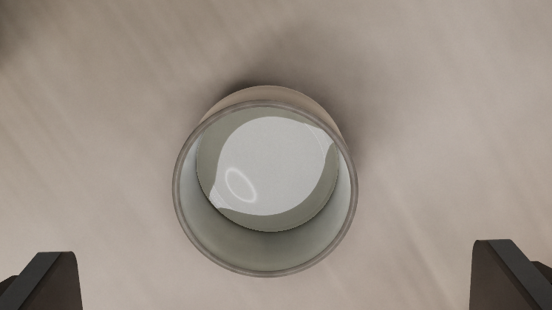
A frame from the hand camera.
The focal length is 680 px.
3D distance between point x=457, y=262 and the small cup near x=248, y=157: 90 millimeters.
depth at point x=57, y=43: 238 millimeters.
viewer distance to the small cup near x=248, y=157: 236 millimeters.
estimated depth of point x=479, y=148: 245 millimeters.
